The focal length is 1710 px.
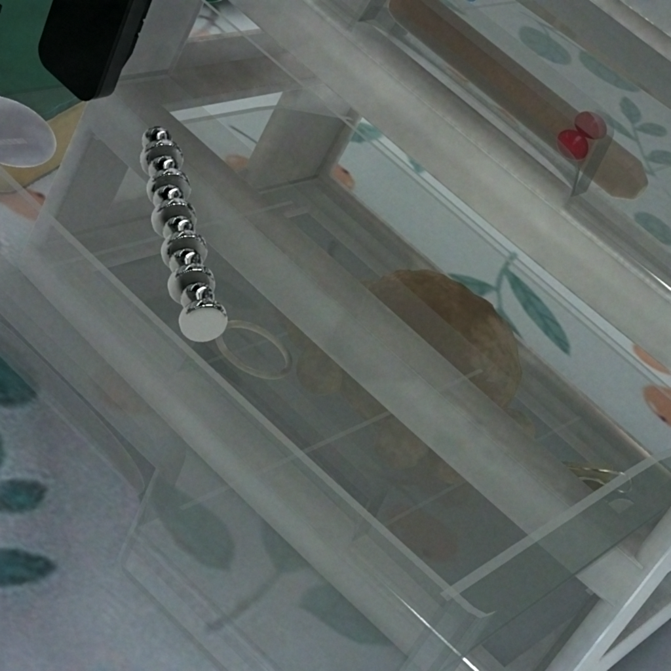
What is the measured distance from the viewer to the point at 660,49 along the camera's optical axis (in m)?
0.39

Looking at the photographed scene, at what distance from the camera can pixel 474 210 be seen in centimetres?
42.8

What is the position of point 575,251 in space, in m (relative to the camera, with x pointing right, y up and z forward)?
(0.058, 0.020, 0.414)

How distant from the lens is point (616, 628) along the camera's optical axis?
1.482ft

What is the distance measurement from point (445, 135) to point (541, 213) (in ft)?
0.11

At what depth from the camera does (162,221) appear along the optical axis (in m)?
0.43

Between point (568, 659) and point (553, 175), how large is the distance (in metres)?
0.13

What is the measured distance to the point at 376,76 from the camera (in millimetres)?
436

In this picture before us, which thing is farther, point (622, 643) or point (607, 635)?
point (622, 643)

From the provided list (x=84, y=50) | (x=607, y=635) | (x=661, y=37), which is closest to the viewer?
(x=661, y=37)

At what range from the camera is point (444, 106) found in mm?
431

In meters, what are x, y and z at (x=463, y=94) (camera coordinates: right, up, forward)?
(0.044, 0.083, 0.591)

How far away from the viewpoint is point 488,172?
423 millimetres

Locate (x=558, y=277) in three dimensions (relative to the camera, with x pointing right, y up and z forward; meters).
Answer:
(0.055, 0.014, 0.419)

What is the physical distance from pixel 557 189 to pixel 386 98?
5.0 centimetres

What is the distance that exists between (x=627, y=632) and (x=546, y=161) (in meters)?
0.17

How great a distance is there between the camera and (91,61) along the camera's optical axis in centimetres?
41.8

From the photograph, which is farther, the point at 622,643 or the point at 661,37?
the point at 622,643

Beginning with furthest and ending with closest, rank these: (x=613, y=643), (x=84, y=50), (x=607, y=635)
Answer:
(x=613, y=643), (x=607, y=635), (x=84, y=50)

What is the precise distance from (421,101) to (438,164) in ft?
0.05

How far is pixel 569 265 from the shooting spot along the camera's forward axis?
1.365 ft

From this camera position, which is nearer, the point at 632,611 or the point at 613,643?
the point at 632,611

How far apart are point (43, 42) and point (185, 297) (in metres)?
0.07
